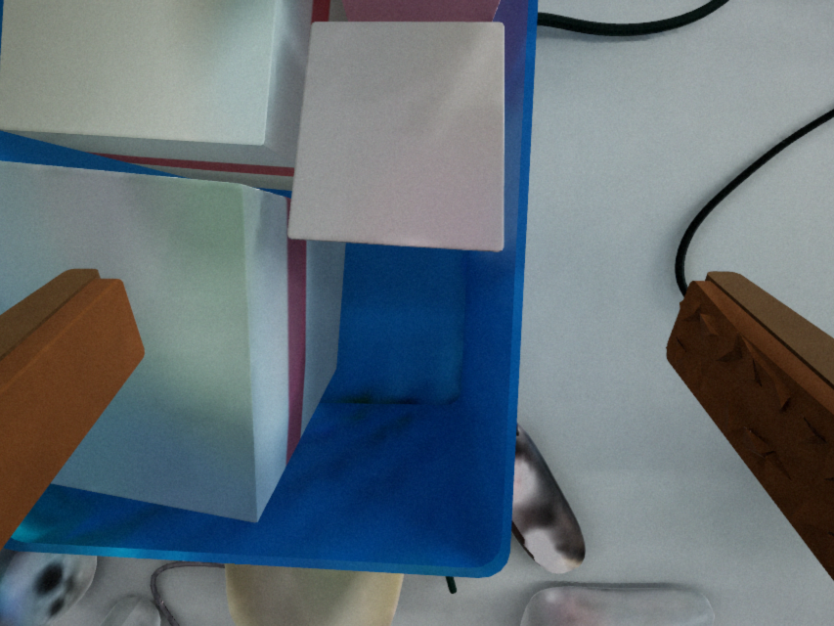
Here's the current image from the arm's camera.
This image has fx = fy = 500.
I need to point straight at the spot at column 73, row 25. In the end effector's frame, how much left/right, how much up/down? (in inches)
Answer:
3.5 inches to the left, then 1.2 inches up
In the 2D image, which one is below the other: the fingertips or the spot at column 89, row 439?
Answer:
the spot at column 89, row 439
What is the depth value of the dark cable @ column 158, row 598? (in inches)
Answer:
approx. 13.2 inches
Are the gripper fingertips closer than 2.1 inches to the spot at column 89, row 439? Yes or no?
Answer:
no
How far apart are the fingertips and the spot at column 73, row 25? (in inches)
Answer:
approx. 5.4 inches
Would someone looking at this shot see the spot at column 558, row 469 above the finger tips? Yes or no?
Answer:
no
